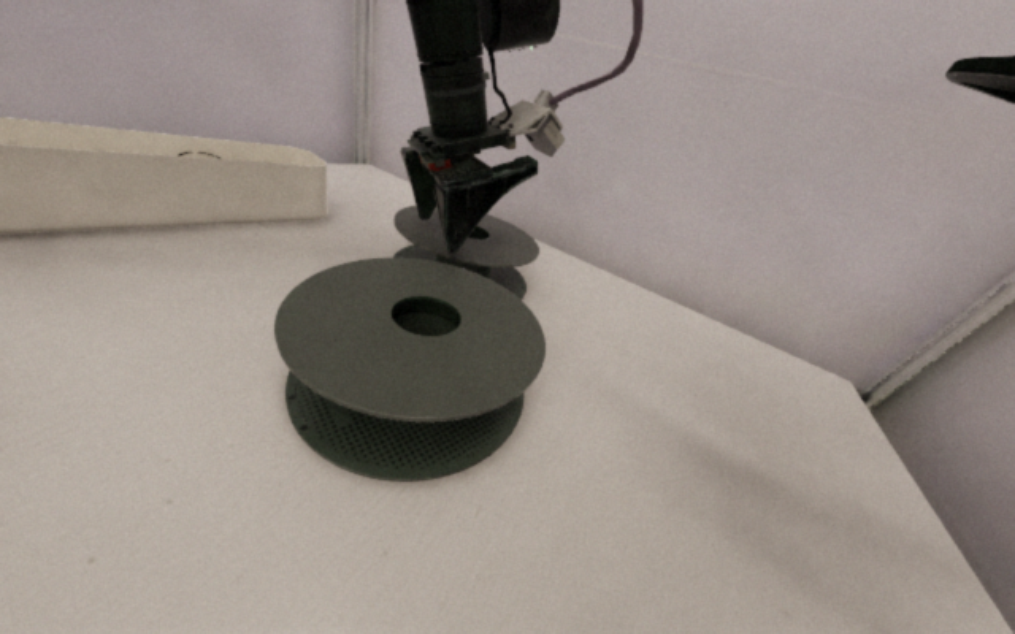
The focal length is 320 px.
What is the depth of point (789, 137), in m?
0.486
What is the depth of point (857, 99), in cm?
44.0
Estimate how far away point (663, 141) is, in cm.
56.2
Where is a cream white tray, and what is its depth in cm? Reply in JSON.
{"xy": [140, 190], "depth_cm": 34.7}
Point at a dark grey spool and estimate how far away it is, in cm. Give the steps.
Position in the image: (419, 357)
Endpoints: (290, 370), (540, 370)
Span in pixels = 540 - 290 = 250 px
Actual span ≈ 15.8 cm
Depth = focal length * actual span / span in pixels = 320 * 15.8 / 250 = 20.2 cm
